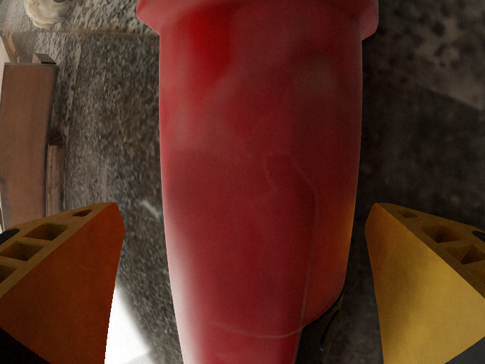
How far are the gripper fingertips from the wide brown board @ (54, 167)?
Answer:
Something like 13.3 inches.
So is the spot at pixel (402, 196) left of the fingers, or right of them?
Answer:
Confirmed: right.
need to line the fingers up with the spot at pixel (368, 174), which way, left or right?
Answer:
Confirmed: right.
